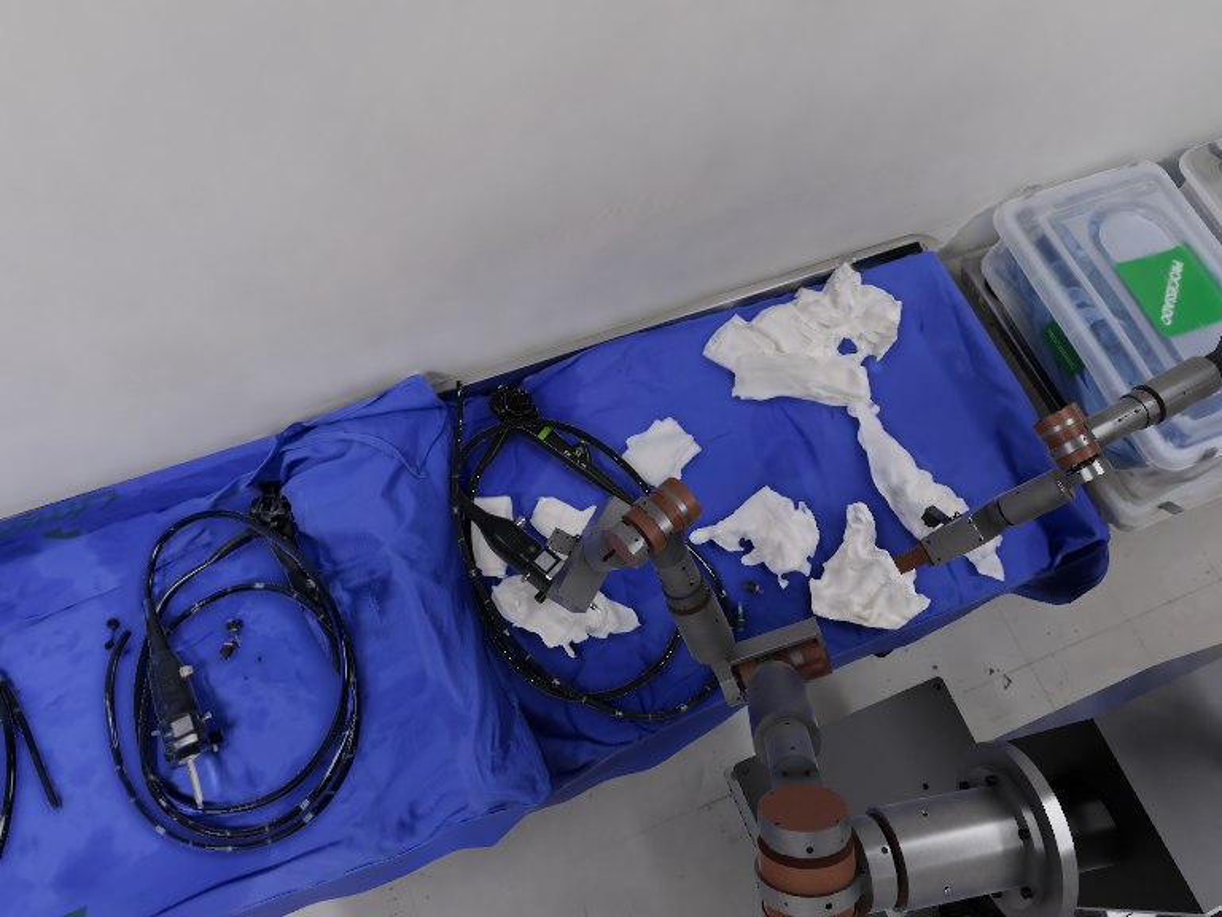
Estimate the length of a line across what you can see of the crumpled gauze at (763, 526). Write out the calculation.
Actual size ≈ 12.5 cm
Opposite edges: (744, 564), (780, 495)
Size in pixels = √((780 − 744)² + (564 − 495)²) = 78 px
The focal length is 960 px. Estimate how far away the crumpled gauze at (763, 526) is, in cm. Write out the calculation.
Depth = focal length × actual size ÷ size in pixels = 960 × 12.5 ÷ 78 = 153.8 cm
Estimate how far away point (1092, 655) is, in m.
2.374
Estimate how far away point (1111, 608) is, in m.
2.428
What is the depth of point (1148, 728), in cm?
88.8
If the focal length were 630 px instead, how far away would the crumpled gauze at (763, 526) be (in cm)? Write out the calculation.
Depth = focal length × actual size ÷ size in pixels = 630 × 12.5 ÷ 78 = 101.0 cm
